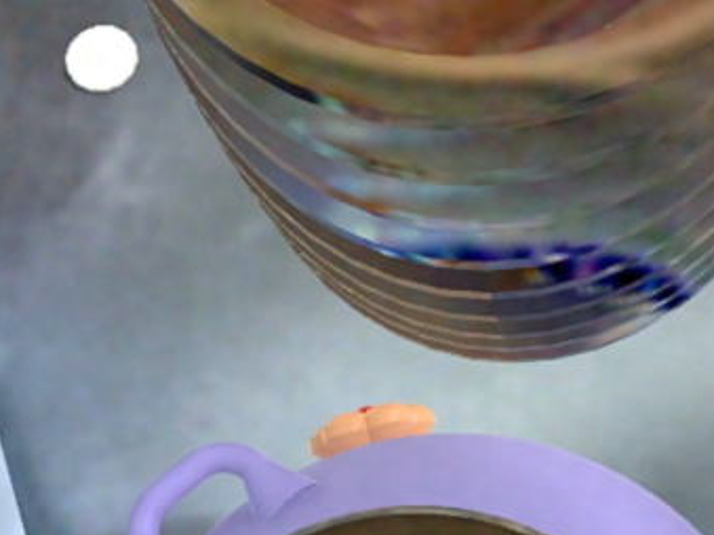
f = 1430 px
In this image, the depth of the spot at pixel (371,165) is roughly 18.3 cm.
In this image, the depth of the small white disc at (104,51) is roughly 33.0 cm.
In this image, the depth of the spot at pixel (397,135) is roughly 18.0 cm.
